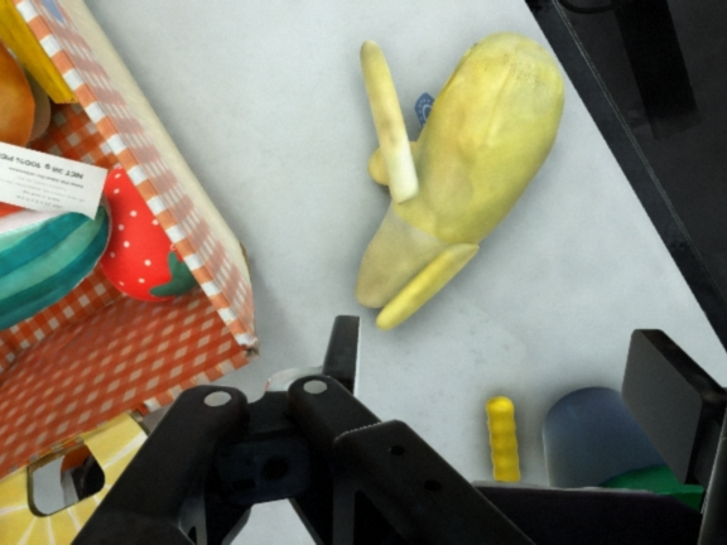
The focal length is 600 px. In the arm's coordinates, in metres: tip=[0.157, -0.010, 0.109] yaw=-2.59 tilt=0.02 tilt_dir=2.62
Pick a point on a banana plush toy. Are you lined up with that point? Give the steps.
Banana plush toy: at (448, 205)
Where the gripper would land: (451, 252)
Gap right in the image ~ -0.004 m
Gap up in the image ~ 0.021 m
Image right, in the arm's axes = (cos(yaw), sin(yaw)) = (cos(-2.59), sin(-2.59)) = (-0.852, -0.524)
Image up, in the arm's axes = (-sin(yaw), cos(yaw)) = (0.524, -0.852)
Move = gap right * image right + gap up * image up = -0.004 * (-0.852, -0.524) + 0.021 * (0.524, -0.852) = (0.014, -0.016) m
Target = tip + move = (0.157, -0.010) + (0.014, -0.016) = (0.171, -0.026) m
Distance to move = sqrt(0.014**2 + (-0.016)**2) = 0.021 m
Lined up (within 0.02 m)? 0.021 >= 0.02, so no
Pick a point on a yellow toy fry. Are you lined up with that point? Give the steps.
Yellow toy fry: at (508, 469)
Where the gripper would land: (451, 252)
Gap right in the image ~ 0.044 m
Gap up in the image ~ -0.131 m
Image right, in the arm's axes = (cos(yaw), sin(yaw)) = (cos(-2.59), sin(-2.59)) = (-0.852, -0.524)
Image up, in the arm's axes = (-sin(yaw), cos(yaw)) = (0.524, -0.852)
Move = gap right * image right + gap up * image up = 0.044 * (-0.852, -0.524) + (-0.131) * (0.524, -0.852) = (-0.106, 0.089) m
Target = tip + move = (0.157, -0.010) + (-0.106, 0.089) = (0.051, 0.079) m
Distance to move = sqrt((-0.106)**2 + 0.089**2) = 0.138 m
Lined up (within 0.02 m)? 0.138 >= 0.02, so no
